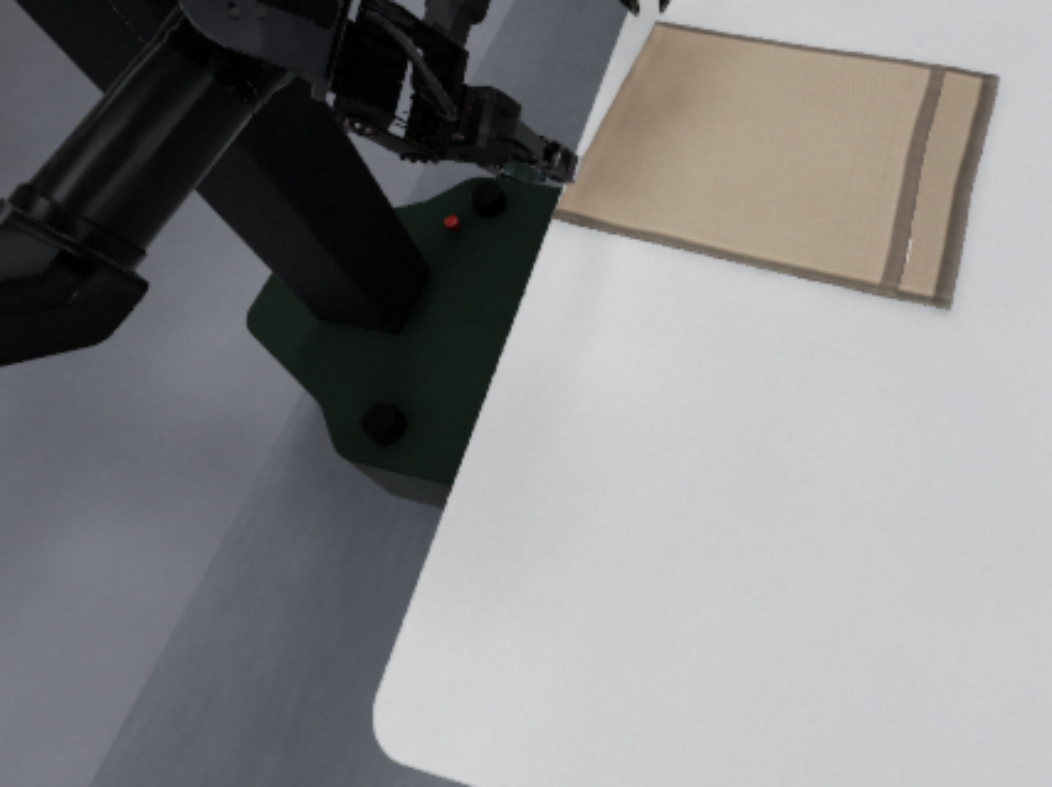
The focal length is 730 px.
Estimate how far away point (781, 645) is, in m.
0.55
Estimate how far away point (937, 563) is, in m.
0.57
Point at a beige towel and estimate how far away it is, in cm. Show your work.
Pixel: (680, 164)
Edges: (605, 115), (970, 192)
Size in the image = sqrt((970 - 605)**2 + (192 - 115)**2) = 373 px
Real size ~ 40.9 cm
Depth = focal length * real size / size in the image = 730 * 40.9 / 373 = 80.0 cm
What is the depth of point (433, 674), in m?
0.57
